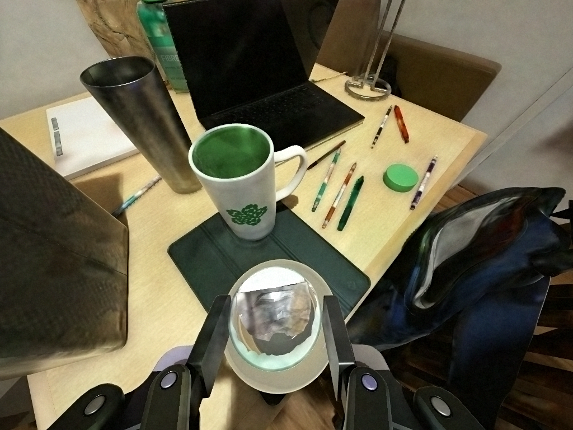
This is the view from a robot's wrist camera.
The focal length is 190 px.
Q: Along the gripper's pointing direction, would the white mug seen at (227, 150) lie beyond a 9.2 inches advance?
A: No
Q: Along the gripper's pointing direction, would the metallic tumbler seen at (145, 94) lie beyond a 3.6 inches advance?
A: Yes
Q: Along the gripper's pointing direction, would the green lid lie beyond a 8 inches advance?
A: Yes
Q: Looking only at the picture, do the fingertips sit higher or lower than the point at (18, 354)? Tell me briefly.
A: In the picture, the fingertips appear higher than the point at (18, 354).
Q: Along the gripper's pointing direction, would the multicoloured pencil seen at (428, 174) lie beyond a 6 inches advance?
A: Yes
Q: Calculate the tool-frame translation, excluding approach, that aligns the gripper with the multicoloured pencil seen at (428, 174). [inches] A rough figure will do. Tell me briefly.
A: Go 11 inches right and 2 inches up.
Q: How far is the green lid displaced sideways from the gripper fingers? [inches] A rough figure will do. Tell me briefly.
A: Looks like 9 inches right.
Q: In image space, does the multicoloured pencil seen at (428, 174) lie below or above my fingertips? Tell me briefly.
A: The multicoloured pencil seen at (428, 174) appears above the fingertips in the photo.
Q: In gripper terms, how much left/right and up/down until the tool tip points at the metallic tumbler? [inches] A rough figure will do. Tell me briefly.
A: Correction is 6 inches left and 6 inches up.
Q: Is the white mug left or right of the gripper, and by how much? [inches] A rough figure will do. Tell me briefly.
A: Probably 3 inches left.
